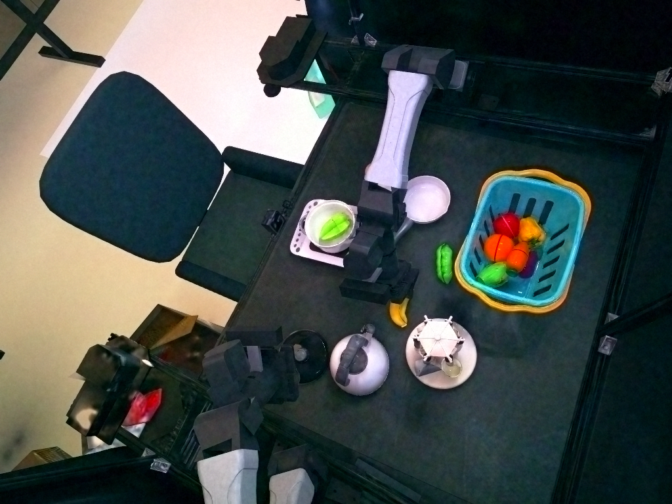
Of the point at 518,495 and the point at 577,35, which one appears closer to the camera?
the point at 518,495

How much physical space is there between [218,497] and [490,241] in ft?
2.153

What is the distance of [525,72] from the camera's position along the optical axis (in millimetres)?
1013

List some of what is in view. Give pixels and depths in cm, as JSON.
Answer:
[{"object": "round kitchenware", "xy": [360, 387], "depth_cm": 79.8}, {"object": "orange carrot", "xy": [516, 260], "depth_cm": 78.5}, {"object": "teal basket", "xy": [518, 293], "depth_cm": 83.0}]

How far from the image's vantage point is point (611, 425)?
2.036 ft

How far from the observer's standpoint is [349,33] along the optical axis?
1.193 m

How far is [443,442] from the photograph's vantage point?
774 millimetres

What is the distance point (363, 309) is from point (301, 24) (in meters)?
0.860

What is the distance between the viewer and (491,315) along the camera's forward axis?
2.728 ft

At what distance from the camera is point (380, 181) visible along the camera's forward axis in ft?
2.219

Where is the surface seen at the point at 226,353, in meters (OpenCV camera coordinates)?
(-0.160, 0.148, 0.589)

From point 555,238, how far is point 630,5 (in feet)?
1.558

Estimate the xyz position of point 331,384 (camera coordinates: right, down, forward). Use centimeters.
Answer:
(-1.1, 28.5, 86.6)

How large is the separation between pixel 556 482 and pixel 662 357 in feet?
1.043

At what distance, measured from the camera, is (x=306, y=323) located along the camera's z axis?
92.9cm

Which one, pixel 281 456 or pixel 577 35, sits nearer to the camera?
pixel 281 456

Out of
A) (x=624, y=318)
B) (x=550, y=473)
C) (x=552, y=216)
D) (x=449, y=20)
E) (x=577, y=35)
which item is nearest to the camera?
(x=624, y=318)

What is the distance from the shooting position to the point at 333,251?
0.910m
